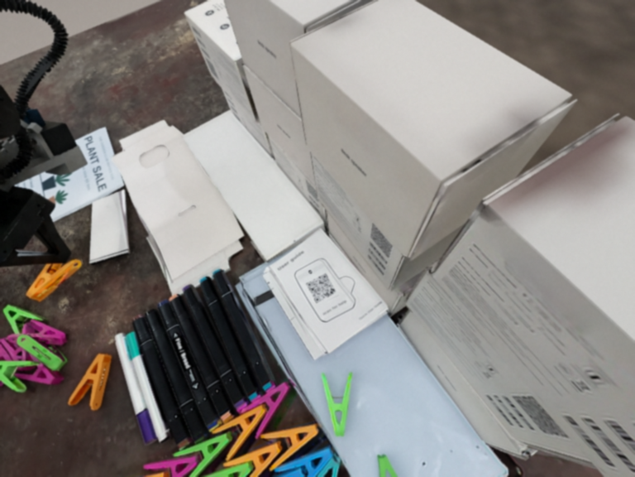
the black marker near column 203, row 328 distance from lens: 14 in.
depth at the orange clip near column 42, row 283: 13 in.
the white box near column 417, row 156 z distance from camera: 5 in.
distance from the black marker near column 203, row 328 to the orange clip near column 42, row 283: 7 in.
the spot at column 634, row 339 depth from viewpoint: 4 in.
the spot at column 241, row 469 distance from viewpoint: 11 in.
